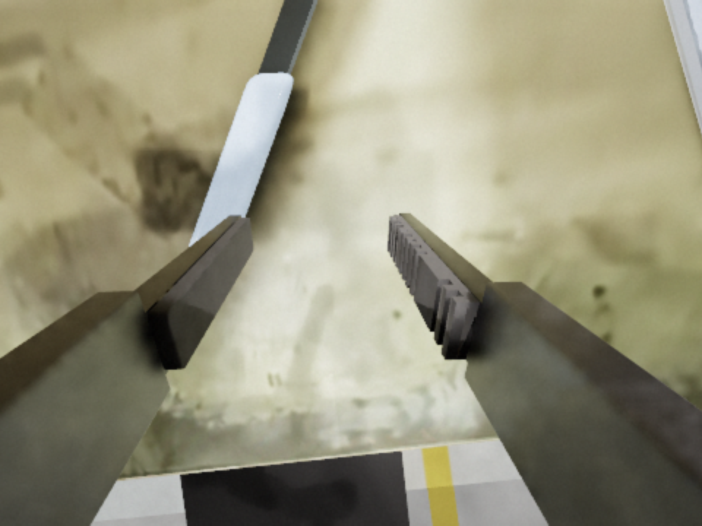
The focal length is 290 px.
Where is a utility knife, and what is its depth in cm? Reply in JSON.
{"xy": [281, 60], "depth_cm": 16.1}
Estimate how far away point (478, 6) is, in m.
0.164
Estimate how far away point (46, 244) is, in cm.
18.3
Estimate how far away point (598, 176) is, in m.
0.166
